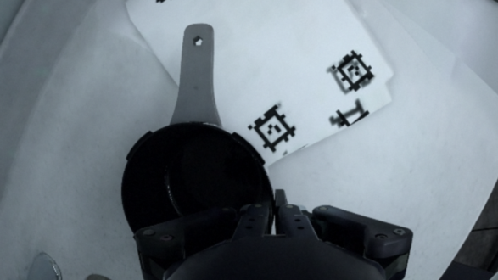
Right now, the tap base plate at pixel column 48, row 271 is 39.7cm from the gripper tips.
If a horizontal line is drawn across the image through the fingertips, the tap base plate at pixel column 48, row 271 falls below it.
